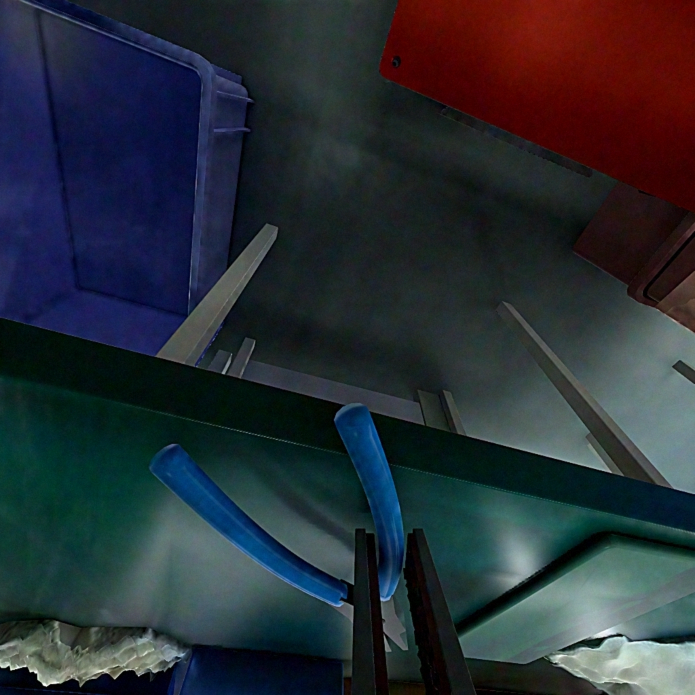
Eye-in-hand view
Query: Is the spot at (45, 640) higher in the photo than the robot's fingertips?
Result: no
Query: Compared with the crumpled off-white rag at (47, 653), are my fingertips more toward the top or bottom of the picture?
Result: top
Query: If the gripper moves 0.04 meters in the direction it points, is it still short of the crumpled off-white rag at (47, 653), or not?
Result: yes
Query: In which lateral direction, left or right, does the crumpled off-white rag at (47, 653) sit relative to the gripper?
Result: left
